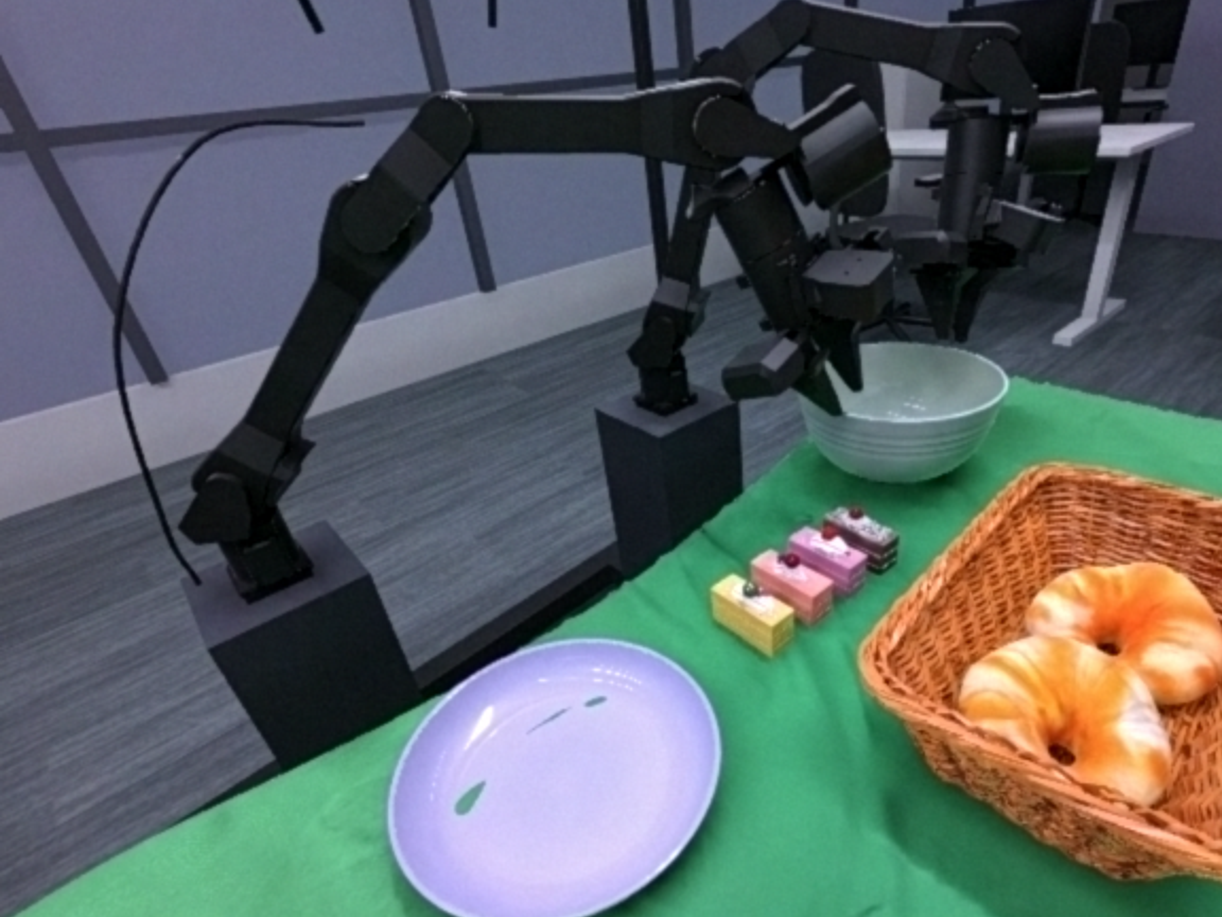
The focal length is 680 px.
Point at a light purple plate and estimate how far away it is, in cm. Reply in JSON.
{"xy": [626, 788], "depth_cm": 41.5}
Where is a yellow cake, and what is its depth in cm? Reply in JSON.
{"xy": [752, 625], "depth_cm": 50.2}
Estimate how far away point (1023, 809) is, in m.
0.350
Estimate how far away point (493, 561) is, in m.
1.848
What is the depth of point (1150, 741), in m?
0.360
